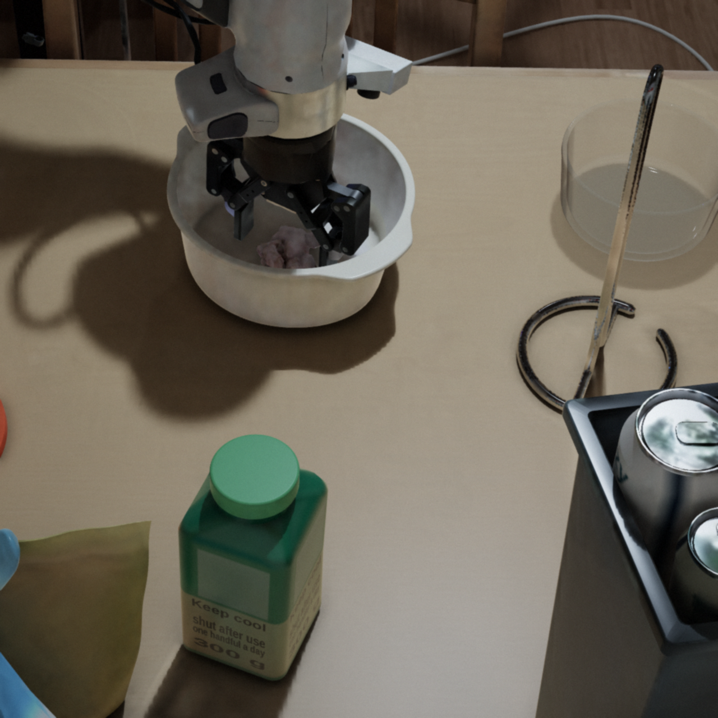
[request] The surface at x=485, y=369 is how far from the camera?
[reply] 1.39 m
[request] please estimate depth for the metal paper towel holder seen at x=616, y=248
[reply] 1.27 m
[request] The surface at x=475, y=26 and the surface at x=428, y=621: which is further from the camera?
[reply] the surface at x=475, y=26
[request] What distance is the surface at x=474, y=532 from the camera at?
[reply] 1.28 m
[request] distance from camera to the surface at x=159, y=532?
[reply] 1.27 m
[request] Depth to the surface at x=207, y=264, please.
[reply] 1.37 m
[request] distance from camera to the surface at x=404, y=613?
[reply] 1.23 m
